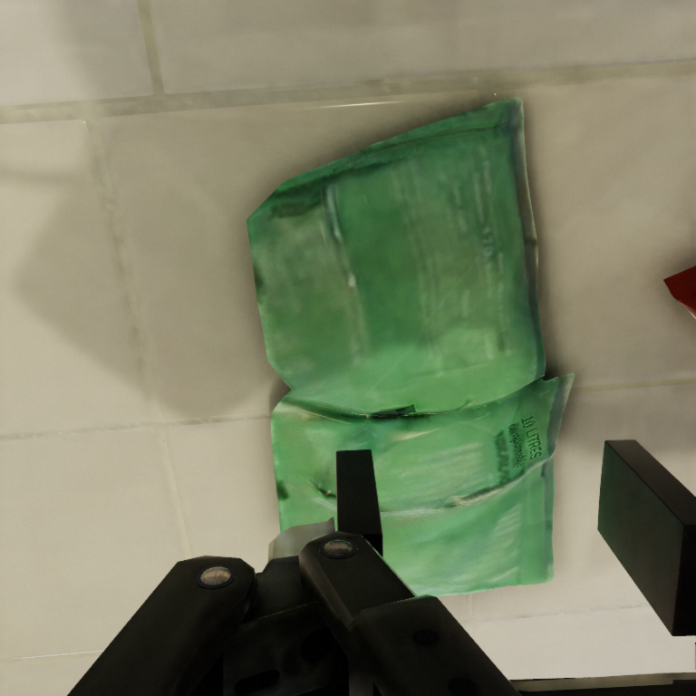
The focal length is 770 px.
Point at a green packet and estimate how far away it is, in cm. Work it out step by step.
Position in the image: (468, 486)
Edges: (273, 369), (542, 340)
Size in pixels = √((542 - 273)² + (369 - 340)²) = 271 px
Real size ≈ 8.5 cm
Depth = focal length × real size / size in pixels = 770 × 8.5 / 271 = 24.2 cm
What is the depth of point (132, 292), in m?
0.239
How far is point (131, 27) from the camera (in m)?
0.201
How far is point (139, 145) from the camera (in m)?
0.216
